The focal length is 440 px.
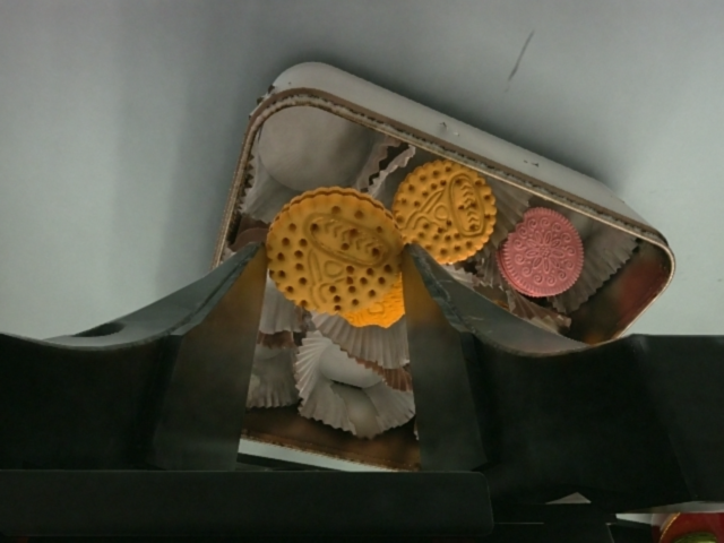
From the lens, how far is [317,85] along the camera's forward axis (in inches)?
6.03

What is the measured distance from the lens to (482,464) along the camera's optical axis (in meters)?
0.07

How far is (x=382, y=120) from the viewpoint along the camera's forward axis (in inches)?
6.06

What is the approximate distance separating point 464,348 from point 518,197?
0.472ft

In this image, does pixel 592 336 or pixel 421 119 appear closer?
pixel 421 119

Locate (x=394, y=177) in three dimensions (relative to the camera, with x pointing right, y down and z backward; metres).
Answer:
(0.016, -0.047, -0.221)

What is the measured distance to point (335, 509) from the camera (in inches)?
1.11

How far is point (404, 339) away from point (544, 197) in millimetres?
127

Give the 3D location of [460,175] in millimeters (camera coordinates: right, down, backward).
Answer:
(45, -44, -203)

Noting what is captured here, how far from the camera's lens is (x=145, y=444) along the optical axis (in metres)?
0.07

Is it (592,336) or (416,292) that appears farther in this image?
(592,336)

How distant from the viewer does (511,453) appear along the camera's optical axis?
0.06 metres

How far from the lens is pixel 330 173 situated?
21.9cm

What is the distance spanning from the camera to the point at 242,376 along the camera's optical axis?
12.3 cm

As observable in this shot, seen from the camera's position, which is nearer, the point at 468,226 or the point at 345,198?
the point at 345,198

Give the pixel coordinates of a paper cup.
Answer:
[316, 384]

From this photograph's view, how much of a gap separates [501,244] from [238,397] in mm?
149

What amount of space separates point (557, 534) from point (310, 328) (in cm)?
21.2

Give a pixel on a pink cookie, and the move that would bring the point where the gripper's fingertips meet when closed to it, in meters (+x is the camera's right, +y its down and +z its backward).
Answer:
(527, 260), offset (0.090, 0.005, -0.073)
